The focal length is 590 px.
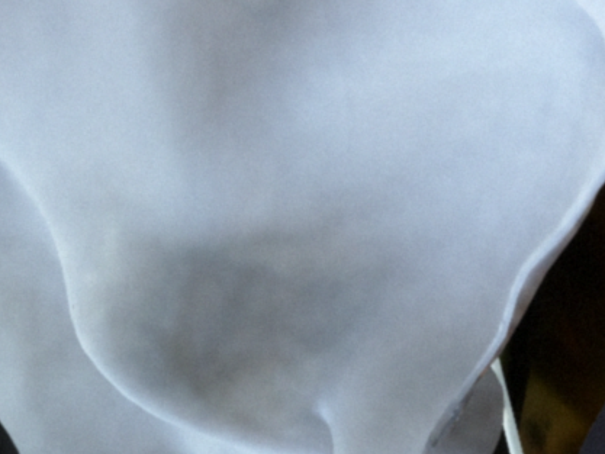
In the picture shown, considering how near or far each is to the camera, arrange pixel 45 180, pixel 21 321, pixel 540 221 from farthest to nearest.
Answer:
pixel 21 321
pixel 45 180
pixel 540 221

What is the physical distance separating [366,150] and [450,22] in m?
0.025

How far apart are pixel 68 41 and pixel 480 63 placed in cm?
5.8

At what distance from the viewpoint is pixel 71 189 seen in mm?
108

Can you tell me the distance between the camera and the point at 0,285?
0.536 ft

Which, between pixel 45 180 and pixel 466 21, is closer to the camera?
pixel 466 21

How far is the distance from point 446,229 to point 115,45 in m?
0.057

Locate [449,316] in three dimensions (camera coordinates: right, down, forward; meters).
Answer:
(0.025, 0.015, 0.098)

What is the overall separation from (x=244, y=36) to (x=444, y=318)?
5.7 cm

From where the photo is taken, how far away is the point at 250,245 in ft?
0.315

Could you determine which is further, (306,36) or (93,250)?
(93,250)

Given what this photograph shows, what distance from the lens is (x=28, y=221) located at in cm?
15.1

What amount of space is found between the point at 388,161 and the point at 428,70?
18mm

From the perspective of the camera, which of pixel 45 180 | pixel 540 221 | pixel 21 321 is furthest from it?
pixel 21 321

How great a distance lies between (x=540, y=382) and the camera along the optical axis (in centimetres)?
117.1

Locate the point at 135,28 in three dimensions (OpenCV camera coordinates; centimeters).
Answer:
(-2.1, -2.5, 7.4)

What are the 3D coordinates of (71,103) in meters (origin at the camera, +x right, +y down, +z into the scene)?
(-0.037, -0.020, 0.094)

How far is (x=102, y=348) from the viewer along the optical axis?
10.4cm

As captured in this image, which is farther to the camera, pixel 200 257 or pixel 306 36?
pixel 200 257

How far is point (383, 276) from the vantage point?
0.101 metres

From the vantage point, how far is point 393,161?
0.088 meters

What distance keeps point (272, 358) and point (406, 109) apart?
0.051 metres

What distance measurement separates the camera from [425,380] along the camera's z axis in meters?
0.099
